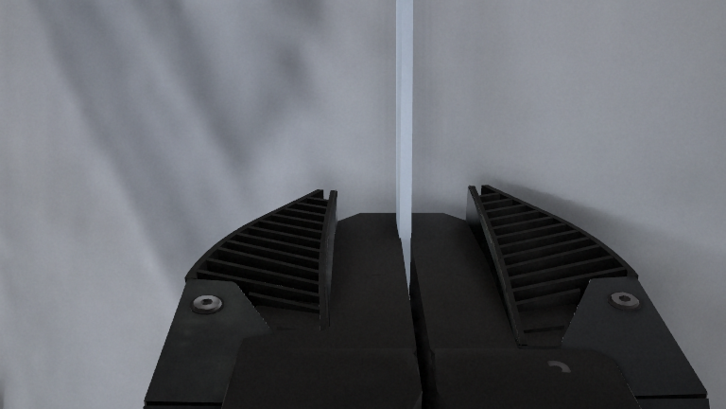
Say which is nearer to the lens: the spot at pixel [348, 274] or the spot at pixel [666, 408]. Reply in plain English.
When the spot at pixel [348, 274] and the spot at pixel [666, 408] are compared by distance to the camera, the closer is the spot at pixel [666, 408].
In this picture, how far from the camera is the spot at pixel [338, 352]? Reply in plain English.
By my estimate, the spot at pixel [338, 352] is 10.9 cm from the camera.
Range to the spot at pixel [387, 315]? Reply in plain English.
From the lens, the spot at pixel [387, 315] is about 12.1 cm away.
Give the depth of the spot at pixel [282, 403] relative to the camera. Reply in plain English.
The spot at pixel [282, 403] is at a depth of 9.7 cm.
